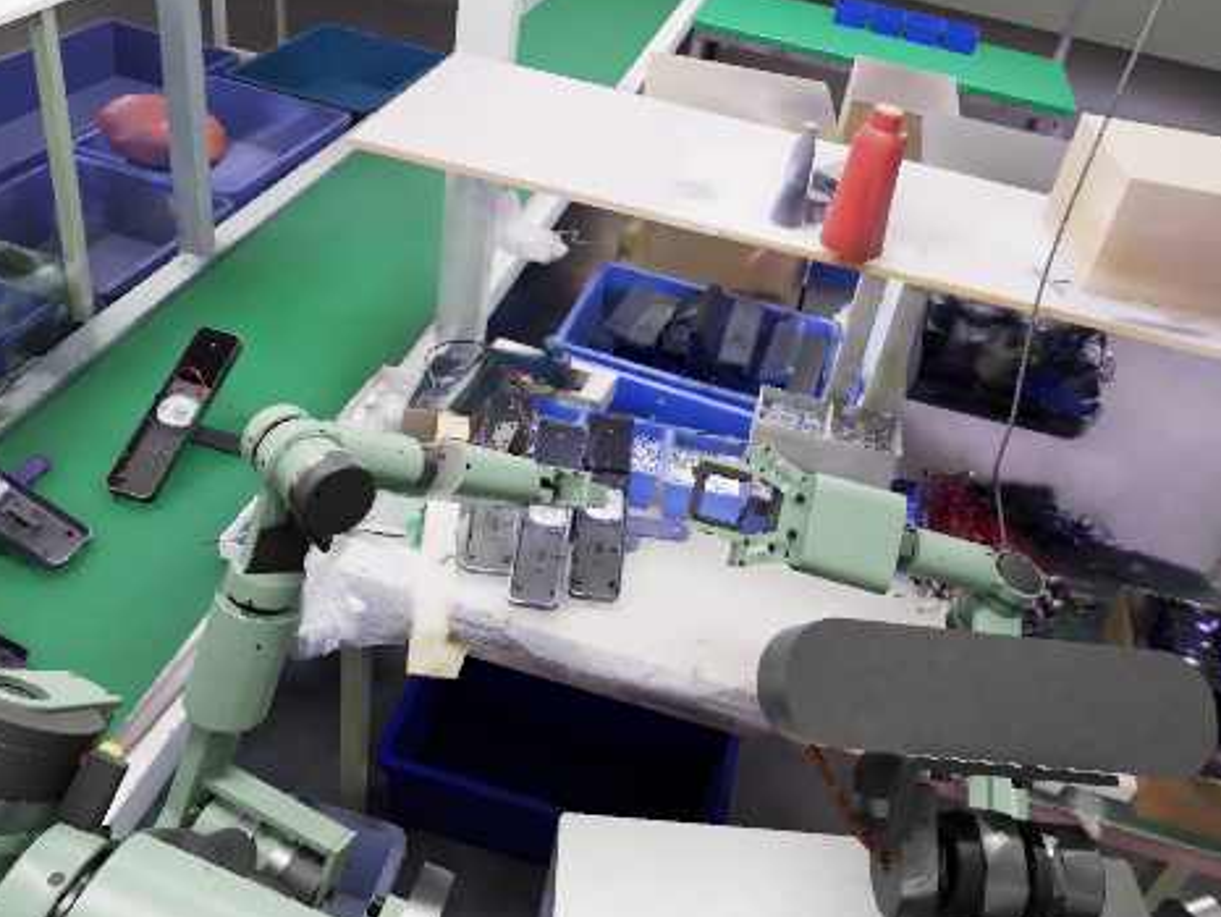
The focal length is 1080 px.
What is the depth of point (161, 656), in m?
1.136
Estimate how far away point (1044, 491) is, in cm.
152.7
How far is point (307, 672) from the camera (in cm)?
194.4
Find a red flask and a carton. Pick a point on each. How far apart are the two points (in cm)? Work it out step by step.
Red flask: at (860, 187), depth ≈ 106.2 cm
Carton: at (1193, 195), depth ≈ 105.8 cm
Gap across the image ≈ 32.4 cm
Depth gap = 106.2 − 105.8 = 0.4 cm
Distance = √(gap across the image² + depth gap²) = √(32.4² + 0.4²) = 32.4 cm
